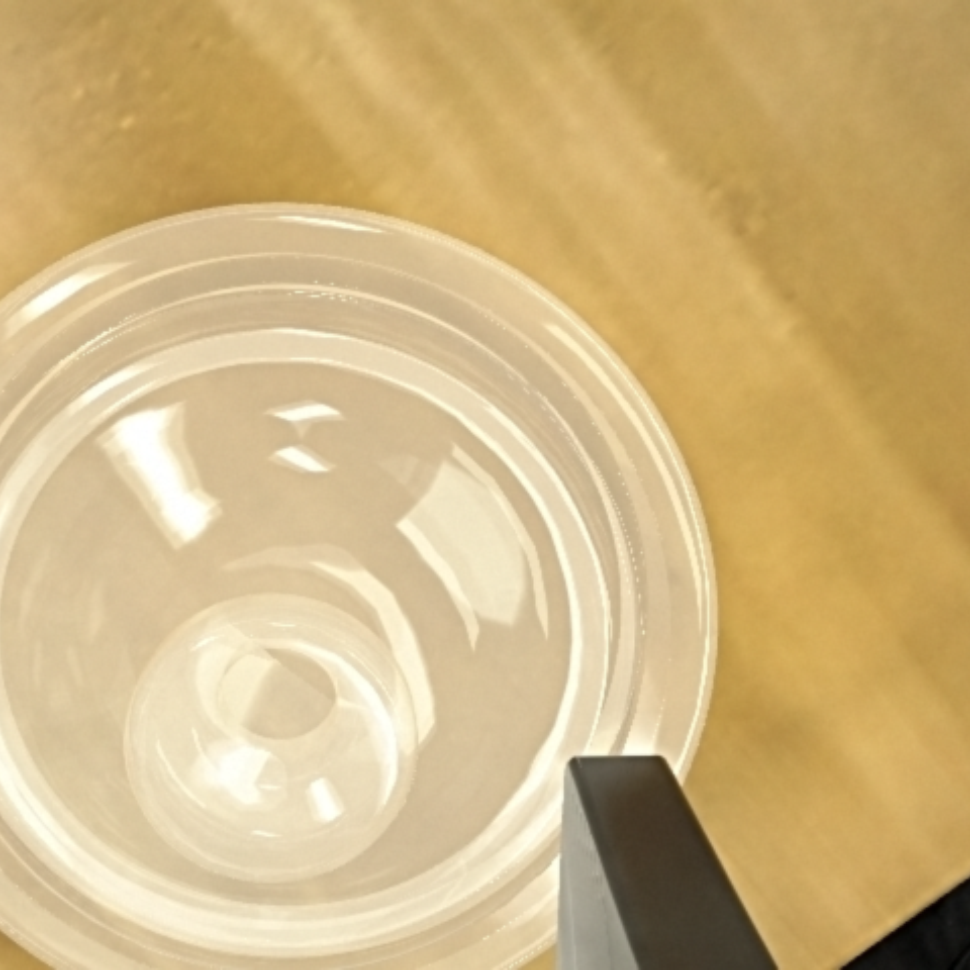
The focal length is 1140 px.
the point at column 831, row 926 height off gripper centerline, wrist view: 36mm down.
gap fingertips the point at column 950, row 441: 94mm.
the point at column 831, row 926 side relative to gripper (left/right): Right.
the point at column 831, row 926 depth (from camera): 143mm.
